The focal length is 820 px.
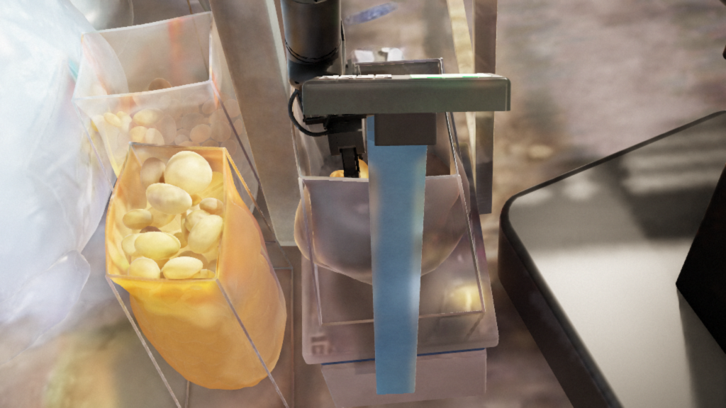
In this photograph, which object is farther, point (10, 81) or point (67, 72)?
point (67, 72)

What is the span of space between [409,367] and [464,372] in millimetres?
243

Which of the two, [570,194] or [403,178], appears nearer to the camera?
[403,178]

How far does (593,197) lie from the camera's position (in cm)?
157.0

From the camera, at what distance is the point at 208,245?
1.384 m

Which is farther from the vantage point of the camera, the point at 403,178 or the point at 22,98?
the point at 22,98

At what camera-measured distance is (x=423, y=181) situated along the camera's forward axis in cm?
100.2

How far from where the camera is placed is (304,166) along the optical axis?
1253 millimetres

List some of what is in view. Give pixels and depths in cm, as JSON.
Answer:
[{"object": "potato", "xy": [157, 250], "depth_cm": 138.6}, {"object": "blue scale post", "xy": [392, 253], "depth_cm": 112.6}, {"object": "weighing scale display", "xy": [411, 122], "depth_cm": 90.4}]

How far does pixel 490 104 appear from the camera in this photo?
852mm

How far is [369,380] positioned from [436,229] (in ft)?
1.518

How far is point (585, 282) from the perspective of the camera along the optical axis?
1.472 meters

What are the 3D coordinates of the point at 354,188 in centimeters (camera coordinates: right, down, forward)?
(-1.2, -2.3, 121.3)

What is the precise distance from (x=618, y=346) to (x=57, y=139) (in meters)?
1.200

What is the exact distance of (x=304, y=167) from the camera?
4.104 ft

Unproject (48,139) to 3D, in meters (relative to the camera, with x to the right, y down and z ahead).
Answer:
(-0.660, -0.135, 1.711)

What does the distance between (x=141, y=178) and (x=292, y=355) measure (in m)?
0.555

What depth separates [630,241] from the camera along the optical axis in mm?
1507
